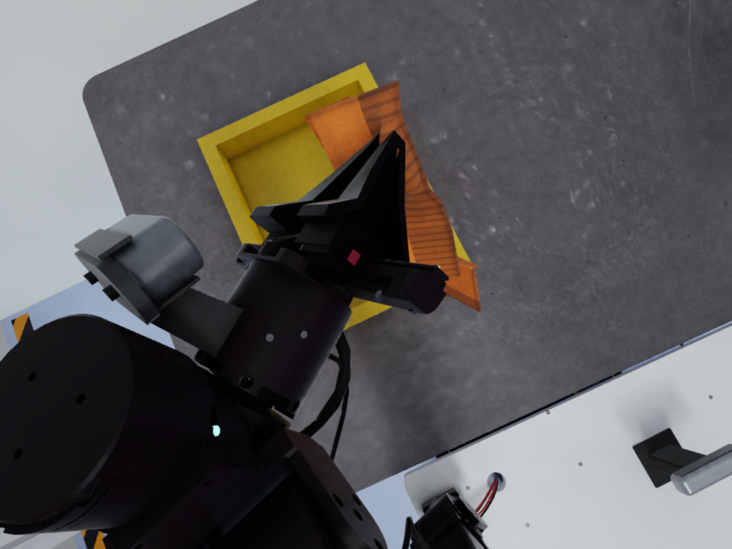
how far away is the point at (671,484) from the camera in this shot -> Approximately 25.1 in.
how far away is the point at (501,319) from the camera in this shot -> Approximately 27.1 in.
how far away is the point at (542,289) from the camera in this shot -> Approximately 27.3 in.
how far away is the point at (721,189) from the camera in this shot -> Approximately 27.8 in.
